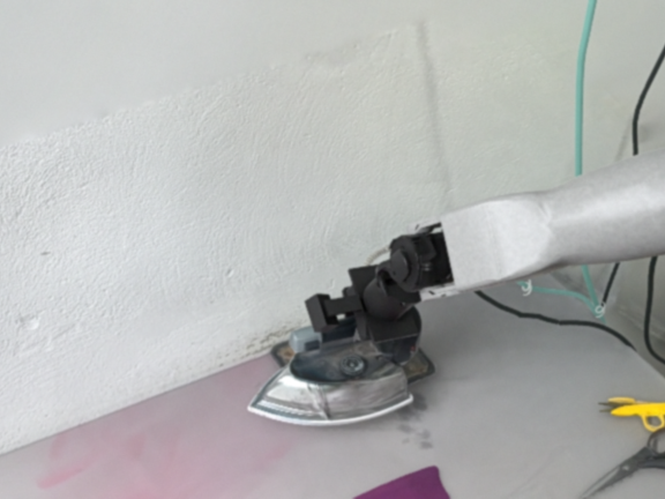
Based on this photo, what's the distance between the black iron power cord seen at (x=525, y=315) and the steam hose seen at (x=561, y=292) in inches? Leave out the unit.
4.0
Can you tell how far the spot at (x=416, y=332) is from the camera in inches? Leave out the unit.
44.5
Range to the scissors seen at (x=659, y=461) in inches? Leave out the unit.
49.4
